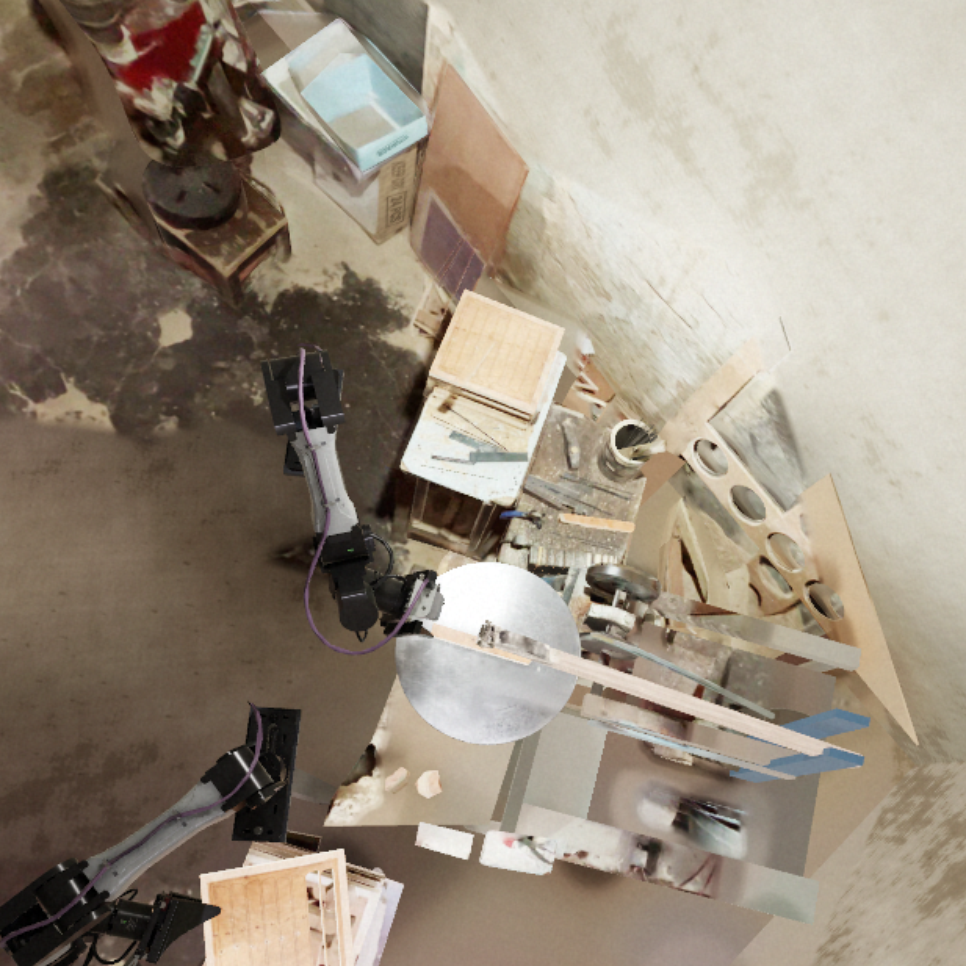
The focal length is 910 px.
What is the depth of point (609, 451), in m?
2.063
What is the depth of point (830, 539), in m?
2.207
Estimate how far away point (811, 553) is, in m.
2.281
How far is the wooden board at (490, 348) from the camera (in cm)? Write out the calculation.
True size ≈ 23.7 cm
Edge pixels: (446, 331), (549, 371)
Size in the image = √((549 - 446)² + (371 - 331)²) = 110 px
Distance = focal length · true size / size in the image = 910 · 23.7 / 110 = 196.1 cm
